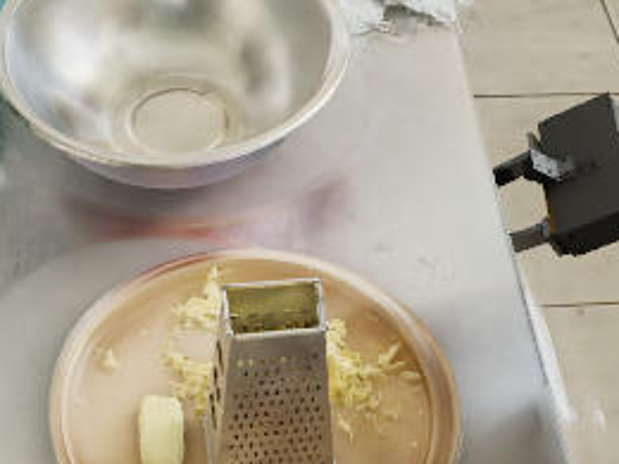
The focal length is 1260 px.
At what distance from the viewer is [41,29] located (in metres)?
1.058

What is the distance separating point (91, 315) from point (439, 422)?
260mm

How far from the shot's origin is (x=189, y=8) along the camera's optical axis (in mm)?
1126

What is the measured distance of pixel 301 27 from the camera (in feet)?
3.555

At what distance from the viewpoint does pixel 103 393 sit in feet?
2.900

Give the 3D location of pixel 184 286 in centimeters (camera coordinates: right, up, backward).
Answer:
(-9.4, -4.1, -94.9)

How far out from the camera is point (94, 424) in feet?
2.841

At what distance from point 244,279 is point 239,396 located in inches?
7.83

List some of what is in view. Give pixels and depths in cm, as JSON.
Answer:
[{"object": "silver metal box grater", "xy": [263, 305], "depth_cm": 77.5}, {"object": "large metal mixing bowl", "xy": [96, 55], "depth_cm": 110.1}]

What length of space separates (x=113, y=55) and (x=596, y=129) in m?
0.504

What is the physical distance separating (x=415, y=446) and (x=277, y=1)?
429 mm

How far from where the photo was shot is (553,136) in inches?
52.32

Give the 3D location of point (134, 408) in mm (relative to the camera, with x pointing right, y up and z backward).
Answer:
(-122, -123, -877)

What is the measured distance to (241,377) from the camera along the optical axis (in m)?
0.757

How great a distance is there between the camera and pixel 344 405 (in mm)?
884
